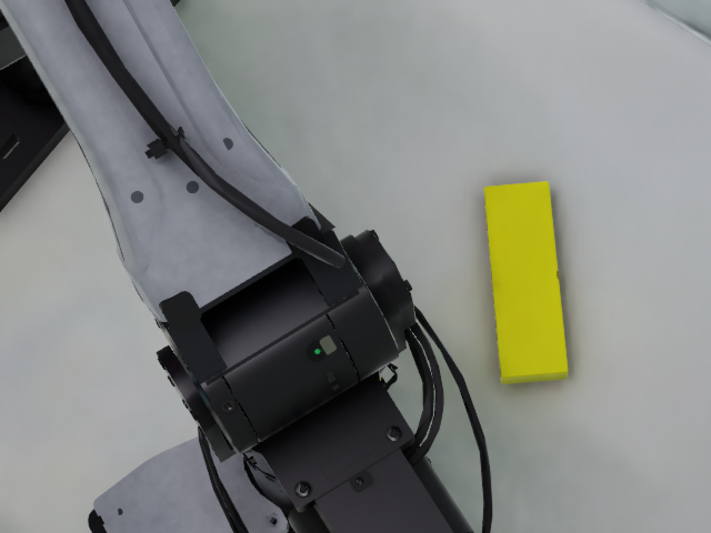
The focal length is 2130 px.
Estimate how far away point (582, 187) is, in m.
1.028
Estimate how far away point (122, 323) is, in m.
1.022
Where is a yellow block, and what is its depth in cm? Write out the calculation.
Location: (537, 320)
Edge pixels: (517, 183), (535, 381)
Size in pixels = sqrt((535 - 517)^2 + (381 - 183)^2) = 199 px
True size: about 9.8 cm
Depth = focal length * true size / size in pixels = 2130 * 9.8 / 199 = 104.9 cm
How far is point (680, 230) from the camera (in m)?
1.017
